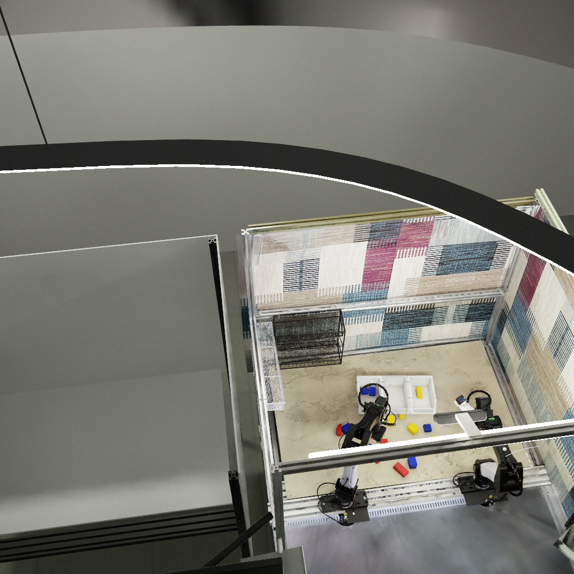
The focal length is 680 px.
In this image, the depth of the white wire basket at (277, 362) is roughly 3.0 meters.
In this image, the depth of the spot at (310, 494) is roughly 3.0 meters.
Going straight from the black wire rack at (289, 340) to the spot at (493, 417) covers 0.9 meters.
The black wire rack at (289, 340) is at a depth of 3.1 meters.
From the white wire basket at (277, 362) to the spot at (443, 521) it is 1.0 meters.
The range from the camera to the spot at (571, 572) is 2.7 meters.
